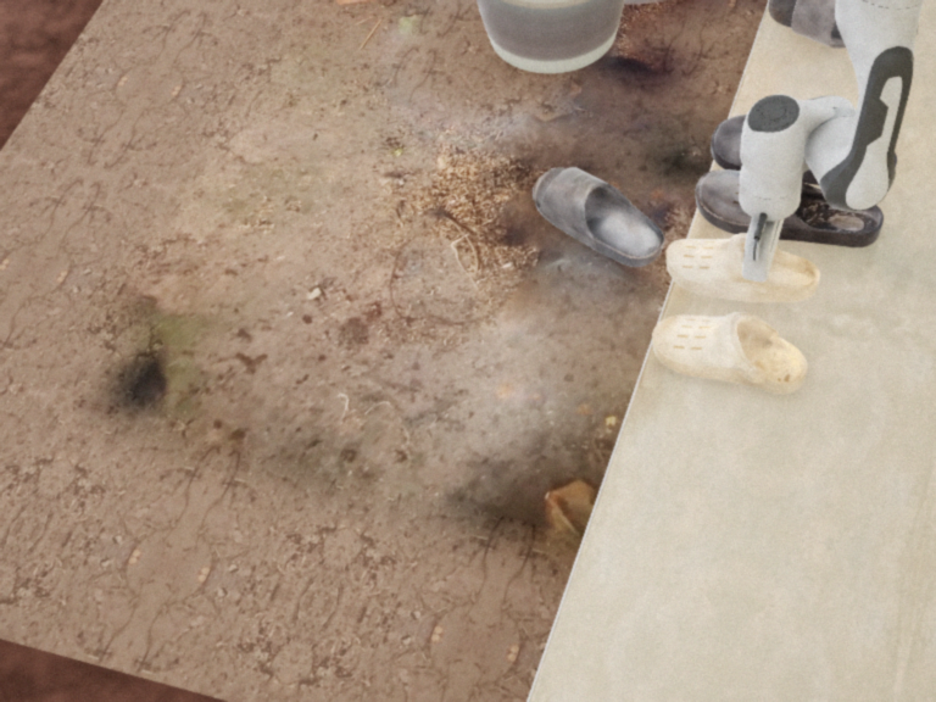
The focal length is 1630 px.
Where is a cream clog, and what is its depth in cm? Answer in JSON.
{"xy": [697, 345], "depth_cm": 237.3}
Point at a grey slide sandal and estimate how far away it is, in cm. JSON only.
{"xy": [581, 200], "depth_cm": 271.9}
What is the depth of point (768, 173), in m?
2.268
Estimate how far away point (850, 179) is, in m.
2.202
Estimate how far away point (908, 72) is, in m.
2.115
